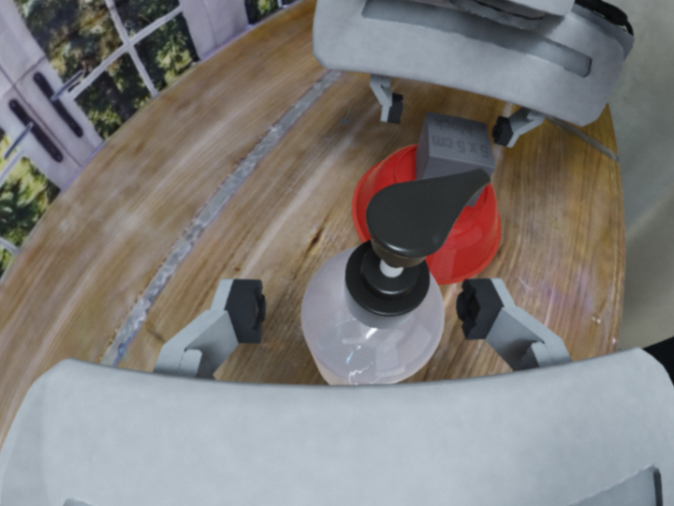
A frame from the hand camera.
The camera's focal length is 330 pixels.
<question>camera to the surface at [631, 167] distance pls</question>
<answer>~21.7 inches.</answer>
<question>From where the camera sits, does the surface at [40, 257] lie nearer than the surface at [217, 393]? (Y/N)</question>
<answer>N.</answer>
<question>I want to know how far the surface at [454, 256] is from the camera.</question>
<answer>~10.9 inches.</answer>
<question>please estimate depth for the surface at [80, 381]</question>
<answer>~2.5 inches.</answer>
<question>Range to the surface at [91, 240]?</question>
<answer>~12.5 inches.</answer>
<question>I want to know how far the surface at [91, 240] is from the surface at [454, 256].</question>
<answer>~15.9 inches.</answer>
<question>Measure the surface at [217, 393] to the surface at [40, 257], straight line.</question>
<answer>~17.2 inches.</answer>
